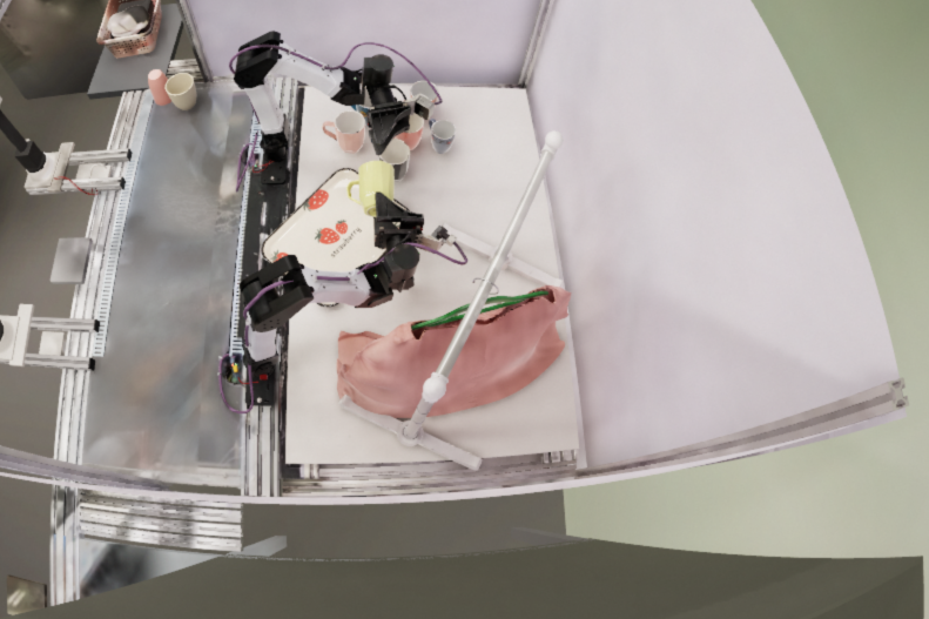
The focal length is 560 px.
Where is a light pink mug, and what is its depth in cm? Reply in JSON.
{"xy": [350, 123], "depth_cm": 156.5}
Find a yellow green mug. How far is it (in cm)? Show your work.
Location: (368, 173)
Edge pixels: (357, 203), (393, 167)
Size in pixels = √((393 - 357)² + (203 - 167)²) = 51 px
True size ≈ 11.8 cm
Depth = focal length · true size / size in pixels = 560 · 11.8 / 51 = 129.6 cm
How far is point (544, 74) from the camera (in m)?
1.60
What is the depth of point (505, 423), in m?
1.27
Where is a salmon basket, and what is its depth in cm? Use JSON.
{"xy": [128, 53], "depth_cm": 173.3}
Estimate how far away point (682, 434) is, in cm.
83.7
